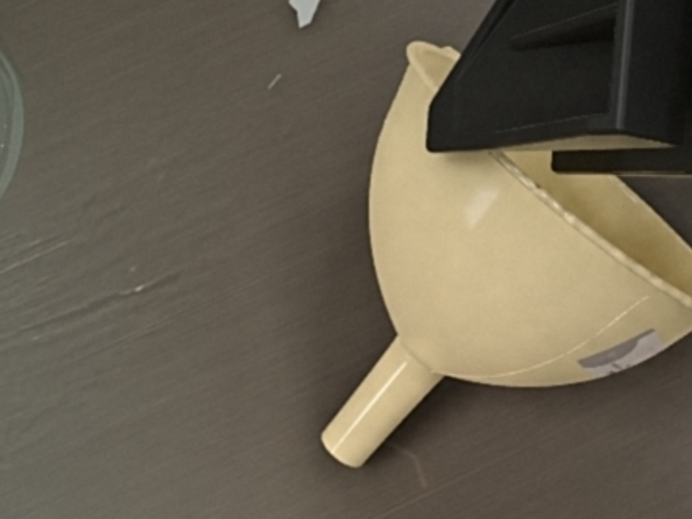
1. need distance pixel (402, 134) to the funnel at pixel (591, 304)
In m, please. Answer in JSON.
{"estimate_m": 0.068}
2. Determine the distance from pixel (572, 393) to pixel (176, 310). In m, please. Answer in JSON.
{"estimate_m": 0.132}
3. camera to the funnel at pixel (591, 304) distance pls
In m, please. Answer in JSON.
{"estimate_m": 0.305}
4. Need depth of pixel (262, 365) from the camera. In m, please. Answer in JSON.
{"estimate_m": 0.399}
